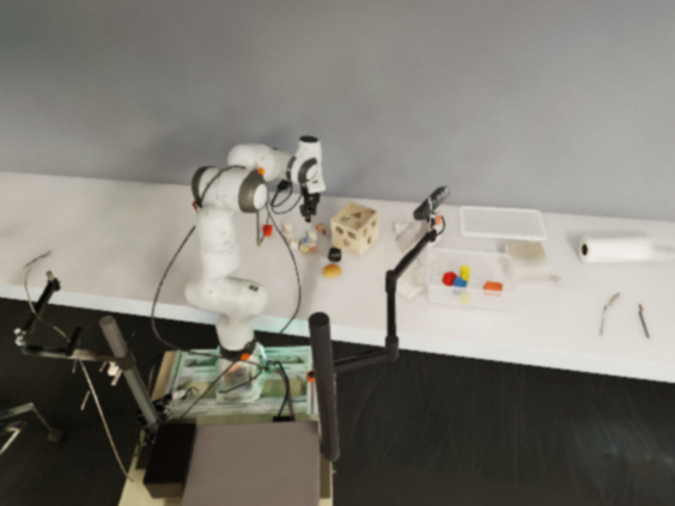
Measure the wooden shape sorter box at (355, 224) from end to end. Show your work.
Real span ≈ 19.6 cm
Edges: (346, 251), (362, 205)
Span in the image = √((362 − 346)² + (251 − 205)²) = 49 px
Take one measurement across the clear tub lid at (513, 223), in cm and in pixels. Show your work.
Real span ≈ 34.2 cm
Edges: (460, 220), (544, 225)
Span in the image = √((544 − 460)² + (225 − 220)²) = 84 px
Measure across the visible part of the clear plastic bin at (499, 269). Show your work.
Real span ≈ 31.0 cm
Edges: (426, 275), (515, 282)
Span in the image = √((515 − 426)² + (282 − 275)²) = 89 px
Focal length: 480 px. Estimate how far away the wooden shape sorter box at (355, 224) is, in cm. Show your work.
Depth = focal length × real span / span in the image = 480 × 19.6 / 49 = 192.0 cm
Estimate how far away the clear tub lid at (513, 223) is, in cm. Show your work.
Depth = focal length × real span / span in the image = 480 × 34.2 / 84 = 195.4 cm
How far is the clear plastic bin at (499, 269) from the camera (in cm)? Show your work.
Depth = focal length × real span / span in the image = 480 × 31.0 / 89 = 167.2 cm
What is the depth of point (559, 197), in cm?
205.6
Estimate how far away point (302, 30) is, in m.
1.81
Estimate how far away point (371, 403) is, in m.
2.61
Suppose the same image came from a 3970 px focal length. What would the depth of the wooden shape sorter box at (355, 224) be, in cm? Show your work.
Depth = focal length × real span / span in the image = 3970 × 19.6 / 49 = 1588.0 cm
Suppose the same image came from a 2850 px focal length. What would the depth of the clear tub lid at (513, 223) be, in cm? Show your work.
Depth = focal length × real span / span in the image = 2850 × 34.2 / 84 = 1160.4 cm
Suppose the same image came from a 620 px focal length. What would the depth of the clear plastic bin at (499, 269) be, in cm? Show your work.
Depth = focal length × real span / span in the image = 620 × 31.0 / 89 = 216.0 cm
